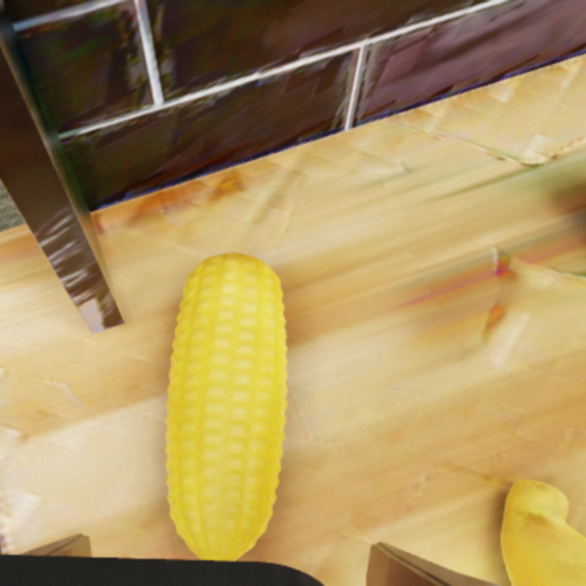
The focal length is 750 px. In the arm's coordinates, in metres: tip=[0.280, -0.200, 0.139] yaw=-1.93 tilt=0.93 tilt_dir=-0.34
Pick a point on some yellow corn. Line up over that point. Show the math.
Yellow corn: pixel (227, 494)
Spot straight below the gripper: (236, 570)
Error right in the picture ≈ -0.001 m
Error up in the picture ≈ 0.018 m
Picture right, in the arm's axes = (cos(yaw), sin(yaw)) = (cos(-1.93), sin(-1.93)) = (-0.352, -0.936)
Picture up, in the arm's axes = (-sin(yaw), cos(yaw)) = (0.936, -0.352)
Move = error right × picture right + error up × picture up = -0.001 × (-0.352, -0.936) + 0.018 × (0.936, -0.352) = (0.017, -0.005) m
Target = tip + move = (0.280, -0.200) + (0.017, -0.005) = (0.297, -0.205) m
Length of the move = √(0.017² + (-0.005)²) = 0.018 m
Already lined up (within 0.02 m)? 0.018 < 0.02, so yes
